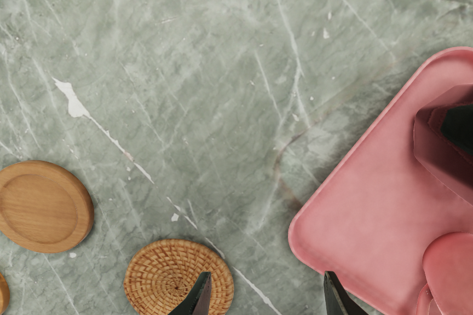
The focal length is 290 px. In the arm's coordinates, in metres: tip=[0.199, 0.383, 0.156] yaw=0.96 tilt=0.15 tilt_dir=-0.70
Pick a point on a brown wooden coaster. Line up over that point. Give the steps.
Brown wooden coaster: at (25, 211)
Where the gripper would land: (268, 213)
Gap right in the image ≈ -0.222 m
Gap up in the image ≈ 0.005 m
Image right, in the arm's axes = (cos(yaw), sin(yaw)) = (cos(0.96), sin(0.96)) = (0.574, 0.819)
Image up, in the arm's axes = (-sin(yaw), cos(yaw)) = (-0.819, 0.574)
Move = gap right × image right + gap up × image up = -0.222 × (0.574, 0.819) + 0.005 × (-0.819, 0.574) = (-0.132, -0.179) m
Goal = tip + move = (0.199, 0.383) + (-0.132, -0.179) = (0.067, 0.204) m
Length of the move = √((-0.132)² + (-0.179)²) = 0.222 m
Lined up already (within 0.02 m)? 0.222 ≥ 0.02, so no
